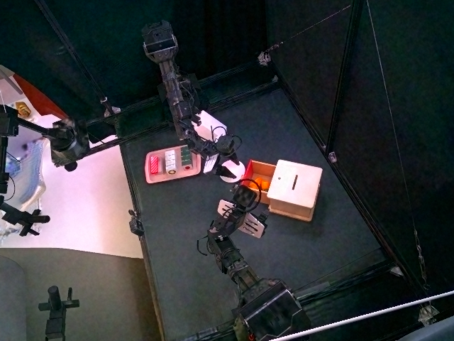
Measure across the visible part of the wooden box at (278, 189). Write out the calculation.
Actual size ~ 18.5 cm
Endpoints: (273, 212), (285, 160)
Size in the image = sqrt((285 - 273)**2 + (212 - 160)**2) = 53 px
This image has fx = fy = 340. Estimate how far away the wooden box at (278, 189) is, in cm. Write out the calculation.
Distance from the camera = focal length * actual size / size in the image = 340 * 18.5 / 53 = 118.7 cm
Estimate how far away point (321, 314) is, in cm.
101.8
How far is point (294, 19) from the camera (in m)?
1.158
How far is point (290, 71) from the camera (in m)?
1.379
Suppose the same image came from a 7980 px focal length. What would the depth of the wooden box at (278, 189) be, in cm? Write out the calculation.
Distance from the camera = focal length * actual size / size in the image = 7980 * 18.5 / 53 = 2785.5 cm
